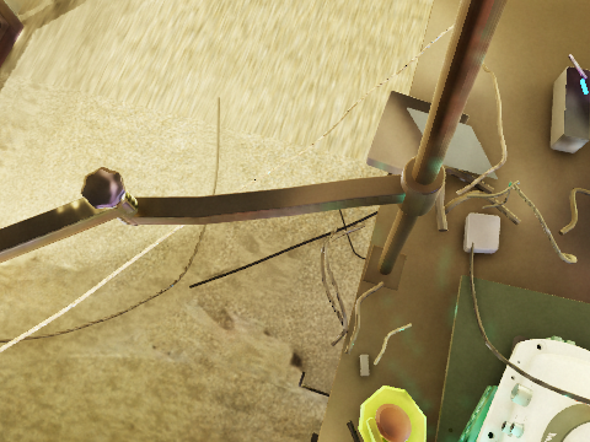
1. Can you tell me whether the small rectangular block located at (x=568, y=127) or point (x=175, y=434) is closer to the camera?
Closer: the small rectangular block located at (x=568, y=127)
2. What's the distance between the power brick located at (x=488, y=233) and point (x=491, y=122)?
It comes to 0.209 metres.
3. Quick one: the power brick located at (x=488, y=233) or point (x=129, y=197), which is farther out from the camera?
The power brick located at (x=488, y=233), it's more distant.
4. Estimate the distance that separates the small rectangular block located at (x=568, y=127) and point (x=562, y=302).
Somewhere around 0.275 metres.
5. From point (x=478, y=408), how far is point (x=556, y=113)?
Around 0.492 metres.
